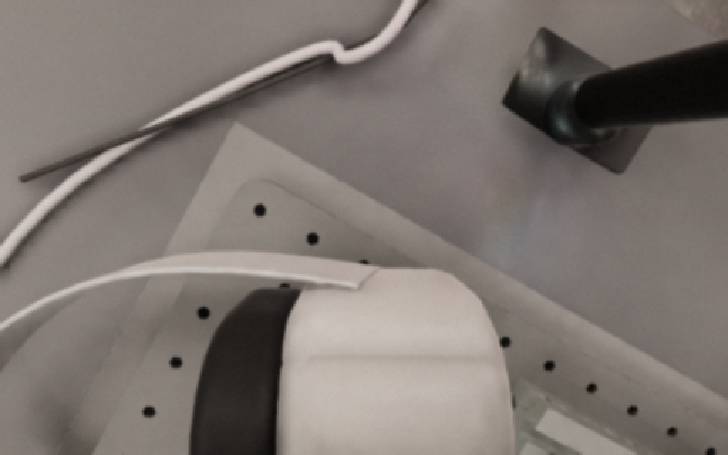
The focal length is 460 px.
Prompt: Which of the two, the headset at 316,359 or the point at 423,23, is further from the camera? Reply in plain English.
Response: Measured from the camera, the farther of the headset at 316,359 and the point at 423,23 is the point at 423,23.

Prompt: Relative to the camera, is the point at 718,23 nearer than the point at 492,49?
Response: No.

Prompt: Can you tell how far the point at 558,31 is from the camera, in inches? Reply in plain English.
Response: In this image, the depth of the point at 558,31 is roughly 8.3 in.

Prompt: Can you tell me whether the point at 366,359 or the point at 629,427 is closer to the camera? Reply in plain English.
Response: Between the point at 366,359 and the point at 629,427, the one that comes first in depth is the point at 366,359.

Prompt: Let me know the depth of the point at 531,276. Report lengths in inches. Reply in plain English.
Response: The distance from the camera to the point at 531,276 comes out to 8.9 in.

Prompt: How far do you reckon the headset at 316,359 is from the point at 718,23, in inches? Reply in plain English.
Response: As the crow flies, the headset at 316,359 to the point at 718,23 is 63.2 in.

